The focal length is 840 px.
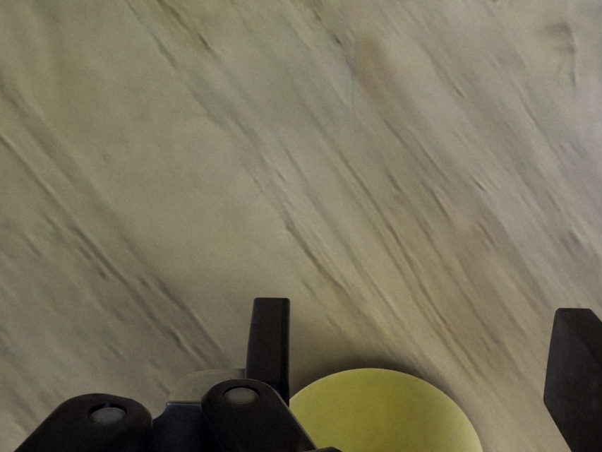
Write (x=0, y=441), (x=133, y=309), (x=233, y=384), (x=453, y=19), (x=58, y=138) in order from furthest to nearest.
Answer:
1. (x=0, y=441)
2. (x=133, y=309)
3. (x=58, y=138)
4. (x=453, y=19)
5. (x=233, y=384)

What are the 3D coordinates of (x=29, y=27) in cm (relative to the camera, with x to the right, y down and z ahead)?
(-9.3, -6.8, 28.9)

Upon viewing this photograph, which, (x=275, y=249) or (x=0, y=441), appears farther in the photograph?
(x=0, y=441)

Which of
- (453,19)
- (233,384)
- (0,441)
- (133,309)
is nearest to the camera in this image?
(233,384)

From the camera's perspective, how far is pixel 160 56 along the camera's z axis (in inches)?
11.38

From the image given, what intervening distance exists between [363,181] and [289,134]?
31 millimetres

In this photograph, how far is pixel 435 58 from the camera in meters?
0.283

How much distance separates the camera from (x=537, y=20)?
27.7 cm

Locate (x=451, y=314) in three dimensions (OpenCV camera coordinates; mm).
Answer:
(56, 33, 315)

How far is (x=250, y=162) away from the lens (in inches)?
11.80

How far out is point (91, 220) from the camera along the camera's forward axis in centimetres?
31.2

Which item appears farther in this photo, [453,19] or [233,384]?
[453,19]

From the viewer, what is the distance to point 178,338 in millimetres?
326

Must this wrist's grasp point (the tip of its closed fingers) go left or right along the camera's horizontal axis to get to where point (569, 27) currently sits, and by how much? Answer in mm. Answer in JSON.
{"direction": "right", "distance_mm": 64}

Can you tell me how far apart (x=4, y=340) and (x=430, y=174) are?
17.8cm

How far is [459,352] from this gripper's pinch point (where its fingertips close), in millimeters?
154

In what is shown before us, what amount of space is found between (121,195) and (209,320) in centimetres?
5.9

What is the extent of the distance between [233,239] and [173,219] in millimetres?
23

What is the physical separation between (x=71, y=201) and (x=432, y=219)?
132mm

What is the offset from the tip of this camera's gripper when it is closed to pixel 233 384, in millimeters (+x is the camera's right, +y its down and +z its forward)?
(-34, 0, -48)

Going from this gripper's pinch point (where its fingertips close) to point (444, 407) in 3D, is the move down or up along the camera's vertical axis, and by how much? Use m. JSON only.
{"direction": "down", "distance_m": 0.042}

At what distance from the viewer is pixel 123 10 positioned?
0.934ft

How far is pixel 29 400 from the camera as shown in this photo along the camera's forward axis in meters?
0.341

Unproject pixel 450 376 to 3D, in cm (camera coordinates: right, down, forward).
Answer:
(5.7, 5.8, 32.4)

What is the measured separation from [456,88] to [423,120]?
0.015m

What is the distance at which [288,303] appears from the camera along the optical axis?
6.32 inches

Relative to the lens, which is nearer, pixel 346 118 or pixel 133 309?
pixel 346 118
